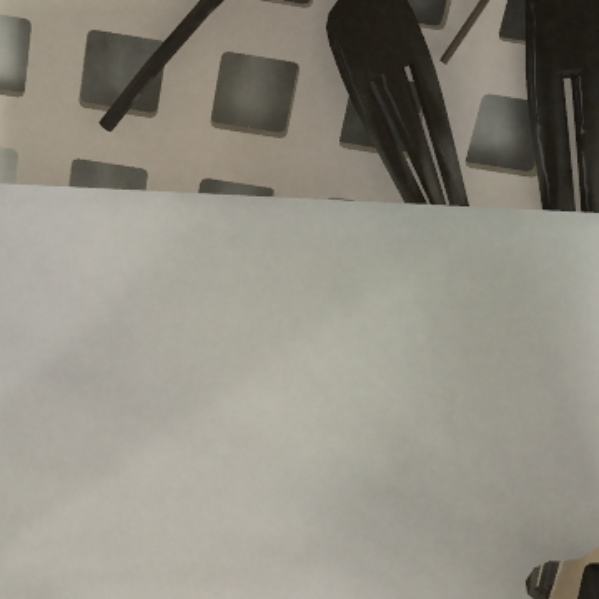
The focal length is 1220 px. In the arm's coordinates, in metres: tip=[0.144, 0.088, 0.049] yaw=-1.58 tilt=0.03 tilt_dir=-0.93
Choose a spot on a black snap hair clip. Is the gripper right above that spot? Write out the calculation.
Black snap hair clip: pixel (564, 25)
Going straight down, the gripper lands at: (219, 436)
Gap right in the picture ~ 0.034 m
Gap up in the picture ~ 0.053 m
Picture right, in the arm's axes = (cos(yaw), sin(yaw)) = (cos(-1.58), sin(-1.58)) = (-0.009, -1.000)
Picture up, in the arm's axes = (-sin(yaw), cos(yaw)) = (1.000, -0.009)
Move = gap right * picture right + gap up * picture up = 0.034 * (-0.009, -1.000) + 0.053 * (1.000, -0.009) = (0.053, -0.034) m
Target = tip + move = (0.144, 0.088) + (0.053, -0.034) = (0.197, 0.054) m
Length of the move = sqrt(0.053**2 + (-0.034)**2) = 0.063 m
Lined up (within 0.02 m)? 0.063 >= 0.02, so no
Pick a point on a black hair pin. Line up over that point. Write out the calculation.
Black hair pin: pixel (128, 100)
Going straight down, the gripper lands at: (219, 436)
Gap right in the picture ~ -0.010 m
Gap up in the picture ~ 0.044 m
Picture right, in the arm's axes = (cos(yaw), sin(yaw)) = (cos(-1.58), sin(-1.58)) = (-0.009, -1.000)
Picture up, in the arm's axes = (-sin(yaw), cos(yaw)) = (1.000, -0.009)
Move = gap right * picture right + gap up * picture up = -0.010 * (-0.009, -1.000) + 0.044 * (1.000, -0.009) = (0.044, 0.010) m
Target = tip + move = (0.144, 0.088) + (0.044, 0.010) = (0.188, 0.098) m
Length of the move = sqrt(0.044**2 + 0.010**2) = 0.045 m
Lined up before the move (within 0.02 m)? 0.045 >= 0.02, so no
